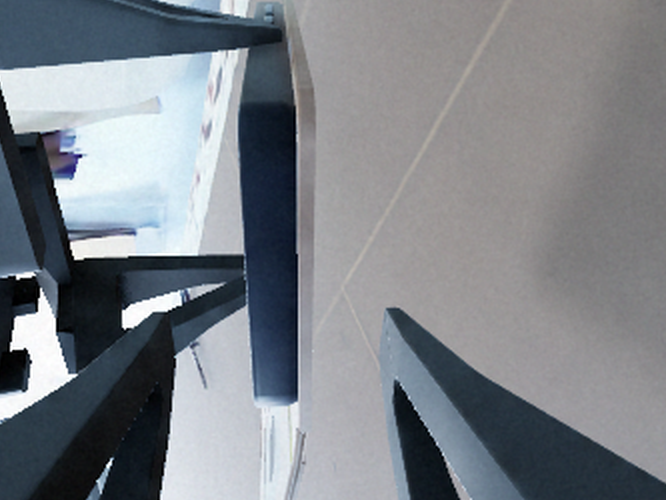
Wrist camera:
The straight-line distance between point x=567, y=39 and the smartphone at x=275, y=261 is 0.300 meters.
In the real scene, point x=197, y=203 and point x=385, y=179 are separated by 0.671 meters, point to point.
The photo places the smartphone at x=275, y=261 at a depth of 0.118 meters.
